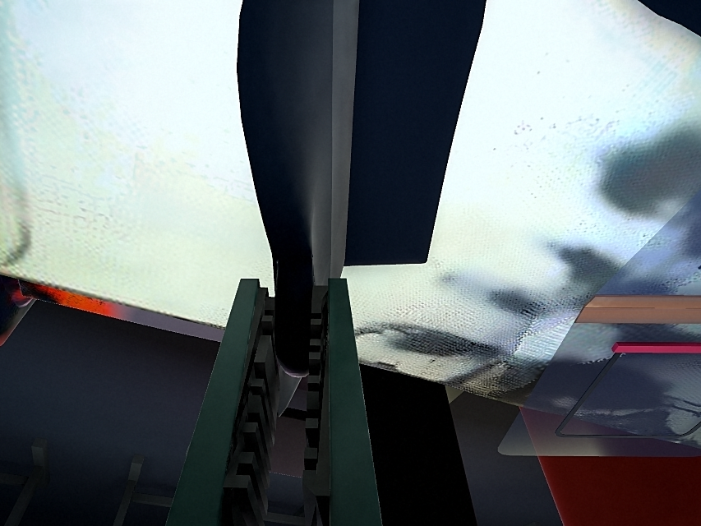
Q: How much distance separates the camera from the point at column 301, row 362 (cm)?
A: From the viewpoint of this photo, the point at column 301, row 362 is 9.2 centimeters away.
Q: Along the viewing direction, how far away is the point at column 468, row 2 (cm)?
A: The distance between the lens and the point at column 468, row 2 is 14.0 centimeters.
Q: the point at column 373, row 247 further from lens than the point at column 455, row 146
A: yep
Q: How far off is the point at column 509, row 145 from whoever took this picture (cm)?
A: From where the picture was taken, the point at column 509, row 145 is about 17.8 centimeters away.
